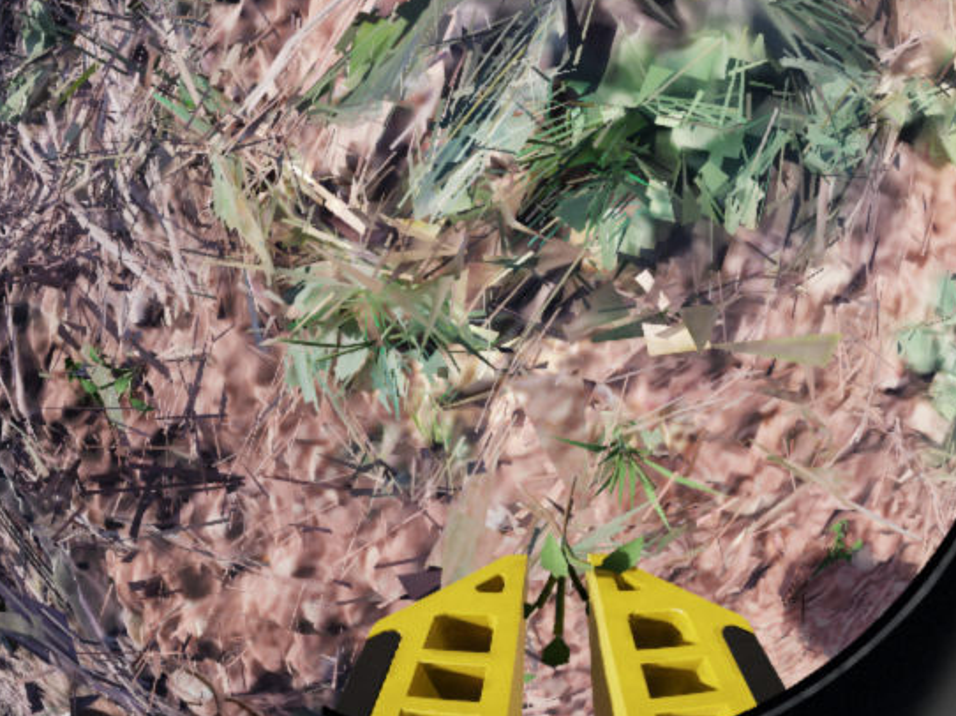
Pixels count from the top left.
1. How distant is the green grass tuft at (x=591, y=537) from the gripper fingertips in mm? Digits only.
31
